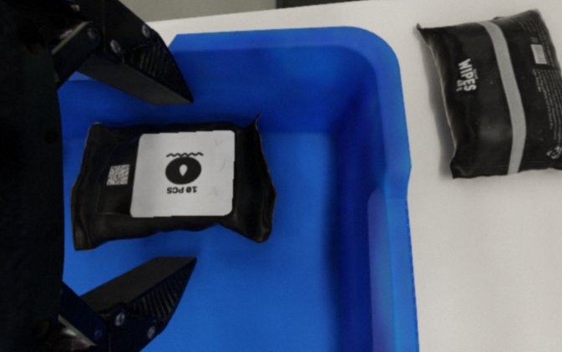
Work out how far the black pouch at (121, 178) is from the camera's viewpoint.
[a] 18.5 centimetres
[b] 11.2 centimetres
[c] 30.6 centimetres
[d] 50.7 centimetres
a

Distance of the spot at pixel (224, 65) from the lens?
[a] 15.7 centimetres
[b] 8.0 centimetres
a

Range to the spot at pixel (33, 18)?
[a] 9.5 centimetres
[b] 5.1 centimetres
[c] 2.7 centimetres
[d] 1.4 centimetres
a

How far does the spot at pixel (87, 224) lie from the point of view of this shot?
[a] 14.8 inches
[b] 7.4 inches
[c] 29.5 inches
b

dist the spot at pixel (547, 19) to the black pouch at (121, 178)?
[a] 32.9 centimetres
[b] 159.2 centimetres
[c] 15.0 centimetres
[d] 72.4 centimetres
a

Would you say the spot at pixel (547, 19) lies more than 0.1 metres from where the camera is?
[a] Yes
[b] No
a

